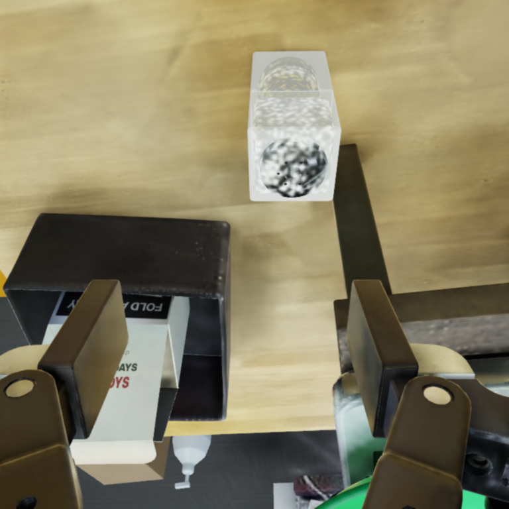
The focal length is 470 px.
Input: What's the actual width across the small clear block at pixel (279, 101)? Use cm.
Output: 3.7
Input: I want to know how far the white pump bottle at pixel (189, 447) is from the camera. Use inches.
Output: 69.2
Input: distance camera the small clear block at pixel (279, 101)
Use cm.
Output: 20.4
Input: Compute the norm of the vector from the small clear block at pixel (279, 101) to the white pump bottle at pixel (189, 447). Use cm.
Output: 176.0
